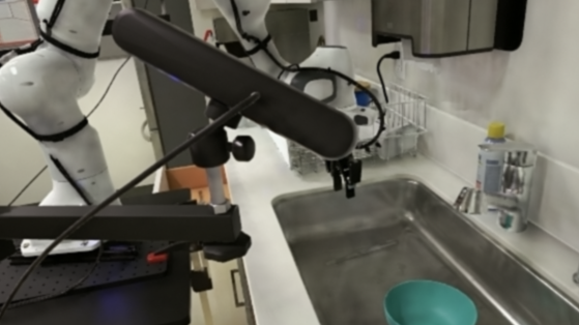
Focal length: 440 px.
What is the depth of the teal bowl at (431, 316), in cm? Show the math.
Actual span ≈ 16.9 cm
Edges: (386, 317), (477, 317)
Span in the image = 477 - 386 = 91 px
Distance = focal length × actual span / span in the image = 440 × 16.9 / 91 = 81.7 cm
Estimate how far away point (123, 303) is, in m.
0.810
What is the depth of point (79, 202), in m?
0.891
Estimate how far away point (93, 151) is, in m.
0.886
